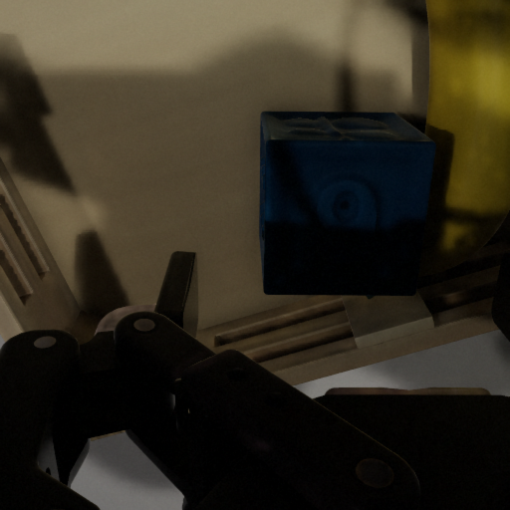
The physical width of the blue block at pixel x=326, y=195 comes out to 55 millimeters.
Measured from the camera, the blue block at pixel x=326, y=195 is 183 millimeters away.
